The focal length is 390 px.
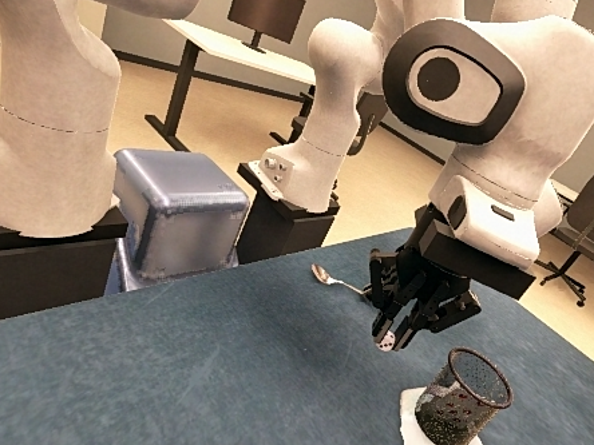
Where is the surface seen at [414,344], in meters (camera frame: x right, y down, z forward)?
(0.199, 0.204, 0.635)

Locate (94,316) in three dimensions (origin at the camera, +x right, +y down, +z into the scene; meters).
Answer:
(-0.224, 0.105, 0.473)

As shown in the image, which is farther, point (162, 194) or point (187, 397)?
point (162, 194)

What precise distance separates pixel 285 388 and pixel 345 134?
515 mm

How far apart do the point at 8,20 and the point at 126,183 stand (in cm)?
35.1

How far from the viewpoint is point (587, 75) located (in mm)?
256

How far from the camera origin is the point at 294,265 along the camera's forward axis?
70.4cm

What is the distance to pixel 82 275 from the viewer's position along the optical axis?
23.29 inches

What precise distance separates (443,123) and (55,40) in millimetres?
390

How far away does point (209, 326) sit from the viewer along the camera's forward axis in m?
0.517

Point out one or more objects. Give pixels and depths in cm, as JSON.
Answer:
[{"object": "black mesh cup", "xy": [448, 409], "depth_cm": 45.7}]

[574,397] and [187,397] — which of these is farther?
[574,397]

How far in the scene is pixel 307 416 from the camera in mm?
455

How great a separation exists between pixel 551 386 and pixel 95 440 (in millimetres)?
725

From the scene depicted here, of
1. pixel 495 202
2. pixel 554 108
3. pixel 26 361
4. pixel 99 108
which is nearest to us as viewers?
pixel 554 108

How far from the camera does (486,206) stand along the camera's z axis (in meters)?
0.292

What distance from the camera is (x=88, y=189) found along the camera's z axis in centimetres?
53.5

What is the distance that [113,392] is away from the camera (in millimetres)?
407
